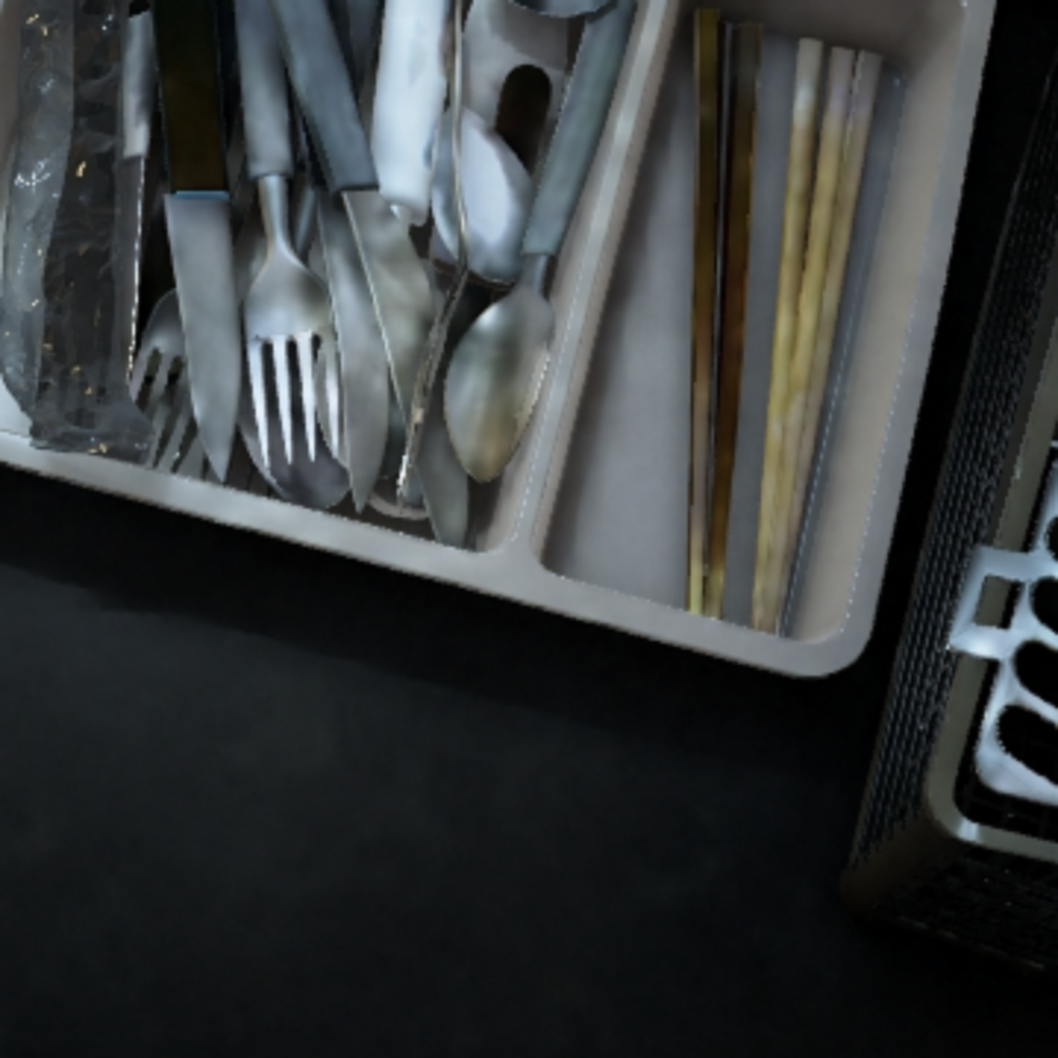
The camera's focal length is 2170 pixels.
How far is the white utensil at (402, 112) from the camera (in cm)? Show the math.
Real size ≈ 2.1 cm
Edge pixels: (373, 109), (443, 117)
Size in pixels = √((443 - 373)² + (117 - 109)²) = 70 px
Distance from the camera = focal length · real size / size in pixels = 2170 · 2.1 / 70 = 65.1 cm
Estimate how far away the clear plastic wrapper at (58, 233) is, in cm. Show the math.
Real size ≈ 3.4 cm
Edge pixels: (3, 236), (126, 230)
Size in pixels = √((126 - 3)² + (236 - 230)²) = 123 px
Distance from the camera = focal length · real size / size in pixels = 2170 · 3.4 / 123 = 60.0 cm
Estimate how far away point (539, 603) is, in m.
0.581
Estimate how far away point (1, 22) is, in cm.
62.5
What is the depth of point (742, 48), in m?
0.676
